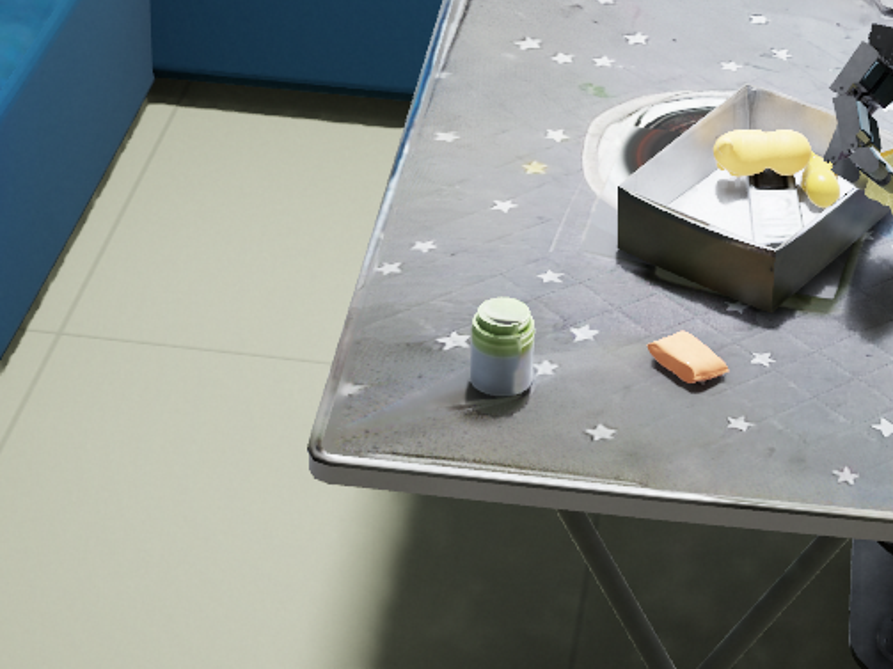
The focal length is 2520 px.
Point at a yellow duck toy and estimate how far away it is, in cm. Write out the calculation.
Location: (782, 160)
Edge pixels: (713, 153), (811, 153)
Span in the image = 811 - 713 = 98 px
Physical span: about 9.9 cm
Depth = focal length * physical span / span in the image = 2520 * 9.9 / 98 = 254.6 cm
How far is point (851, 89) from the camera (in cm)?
236.0
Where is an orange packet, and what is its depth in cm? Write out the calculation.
Location: (677, 355)
Edge pixels: (662, 338), (714, 377)
Span in the image = sqrt((714 - 662)^2 + (377 - 338)^2) = 65 px
Physical span: about 6.1 cm
Depth = focal length * physical span / span in the image = 2520 * 6.1 / 65 = 236.5 cm
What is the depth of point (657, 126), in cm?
268.5
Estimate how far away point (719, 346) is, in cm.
233.9
